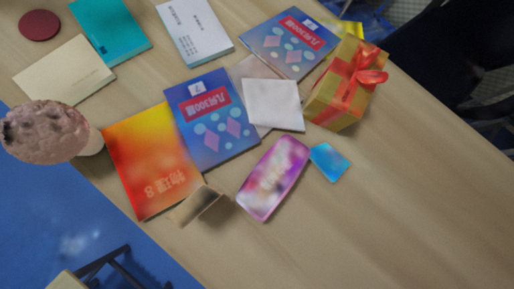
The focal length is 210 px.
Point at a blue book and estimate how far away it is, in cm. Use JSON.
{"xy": [223, 119], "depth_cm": 53.0}
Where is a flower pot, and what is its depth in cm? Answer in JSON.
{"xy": [45, 144], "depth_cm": 34.9}
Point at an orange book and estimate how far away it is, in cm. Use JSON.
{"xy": [164, 178], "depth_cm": 48.7}
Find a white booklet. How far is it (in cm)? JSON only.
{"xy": [185, 19], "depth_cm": 57.9}
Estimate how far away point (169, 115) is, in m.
0.518
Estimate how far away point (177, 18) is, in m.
0.577
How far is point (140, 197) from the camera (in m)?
0.472
